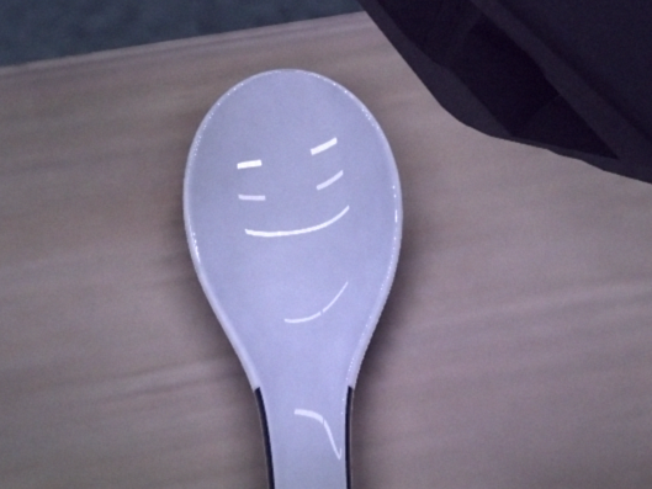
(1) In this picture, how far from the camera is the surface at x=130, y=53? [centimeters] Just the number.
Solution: 50.6
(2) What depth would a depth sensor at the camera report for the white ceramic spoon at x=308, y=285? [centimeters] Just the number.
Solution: 46.6
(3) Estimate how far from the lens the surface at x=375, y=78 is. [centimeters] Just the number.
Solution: 50.5
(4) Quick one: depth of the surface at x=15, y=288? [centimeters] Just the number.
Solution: 46.8
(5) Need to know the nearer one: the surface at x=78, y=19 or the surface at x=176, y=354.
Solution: surface at x=176, y=354
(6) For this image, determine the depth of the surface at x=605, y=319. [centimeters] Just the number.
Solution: 47.1
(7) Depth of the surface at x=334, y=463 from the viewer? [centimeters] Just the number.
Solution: 43.3
